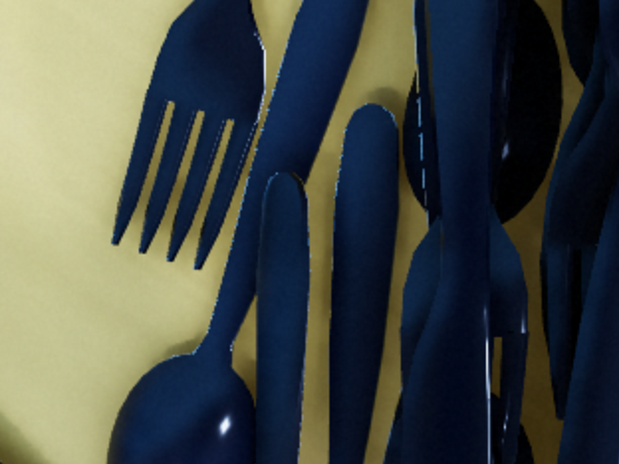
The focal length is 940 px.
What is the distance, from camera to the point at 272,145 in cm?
19.7

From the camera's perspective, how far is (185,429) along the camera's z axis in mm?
194

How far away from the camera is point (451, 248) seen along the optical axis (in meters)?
0.168

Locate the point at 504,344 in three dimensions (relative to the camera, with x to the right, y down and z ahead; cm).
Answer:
(3.6, 2.1, 16.9)

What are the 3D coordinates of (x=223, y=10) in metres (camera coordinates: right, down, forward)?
(-0.016, -0.043, 0.196)

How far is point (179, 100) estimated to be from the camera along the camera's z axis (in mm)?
200

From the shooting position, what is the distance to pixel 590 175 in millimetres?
166

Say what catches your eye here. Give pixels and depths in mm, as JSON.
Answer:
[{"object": "dark blue fork", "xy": [223, 66], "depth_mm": 198}]

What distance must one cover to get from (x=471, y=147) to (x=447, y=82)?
12mm

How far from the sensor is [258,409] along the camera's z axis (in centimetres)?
19.5

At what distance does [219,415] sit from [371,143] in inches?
2.51

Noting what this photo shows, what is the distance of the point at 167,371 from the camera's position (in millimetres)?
198

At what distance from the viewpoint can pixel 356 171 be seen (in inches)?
7.59
